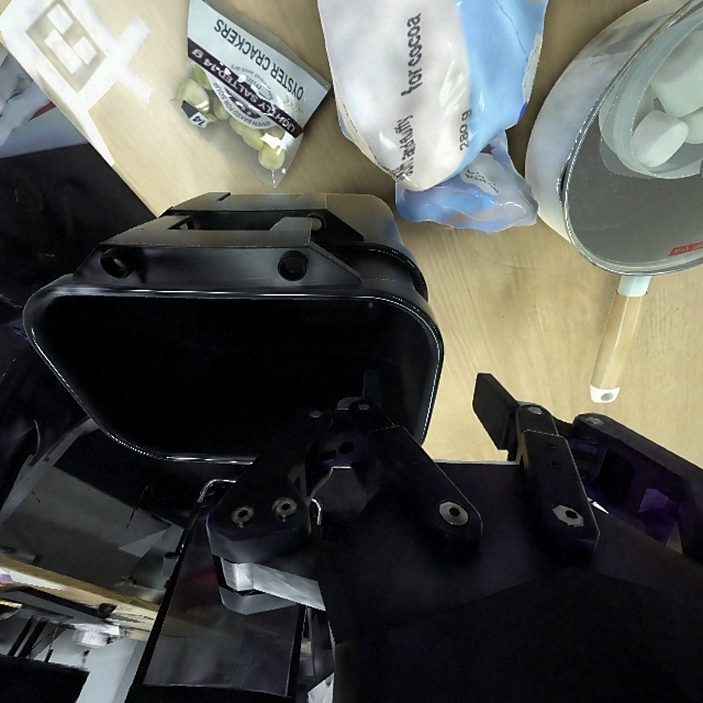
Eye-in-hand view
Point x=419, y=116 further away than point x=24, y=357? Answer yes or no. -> No.
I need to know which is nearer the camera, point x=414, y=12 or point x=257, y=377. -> Point x=414, y=12.
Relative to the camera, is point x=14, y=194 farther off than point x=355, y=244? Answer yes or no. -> Yes.
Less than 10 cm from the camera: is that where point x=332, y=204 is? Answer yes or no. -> No.
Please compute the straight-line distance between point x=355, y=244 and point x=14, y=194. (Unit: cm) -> Approximately 146.7 cm.
